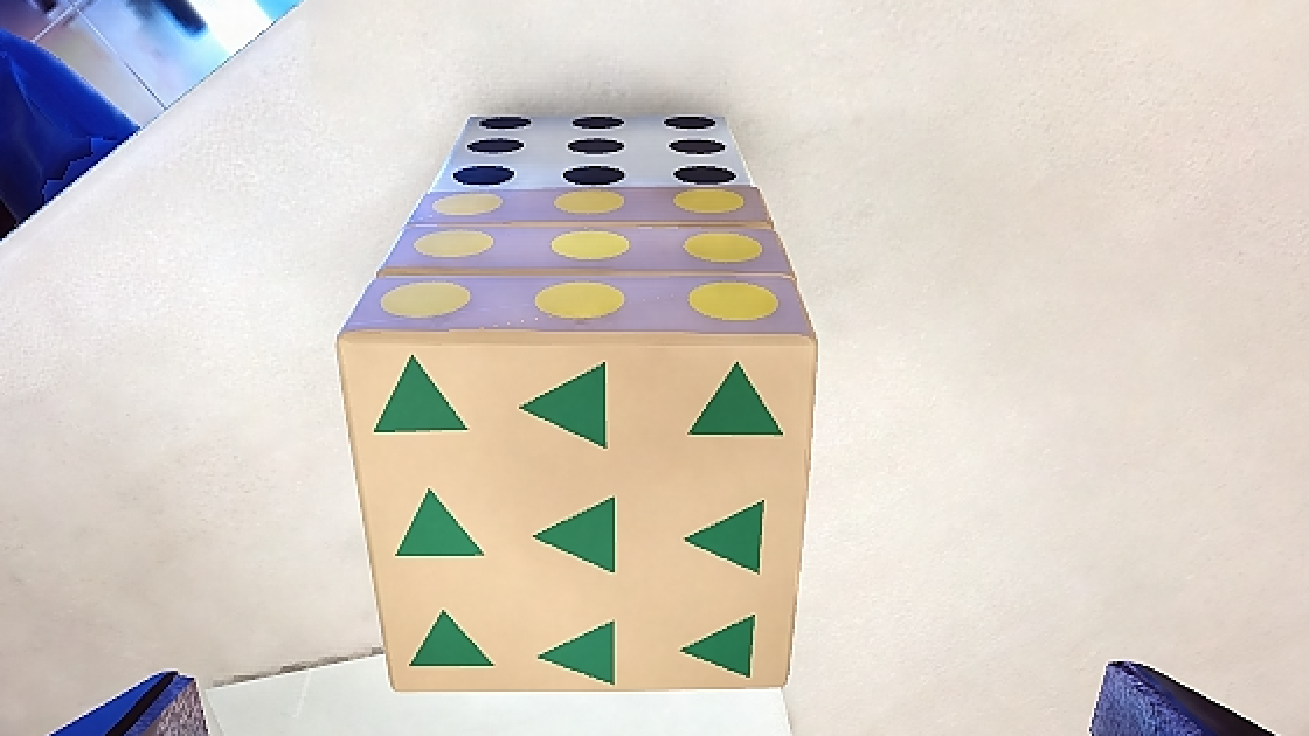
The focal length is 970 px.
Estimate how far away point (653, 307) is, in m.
0.12
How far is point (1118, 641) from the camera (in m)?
0.29
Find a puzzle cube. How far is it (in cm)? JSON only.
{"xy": [585, 473], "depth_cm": 12.0}
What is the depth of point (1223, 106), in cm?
21.3
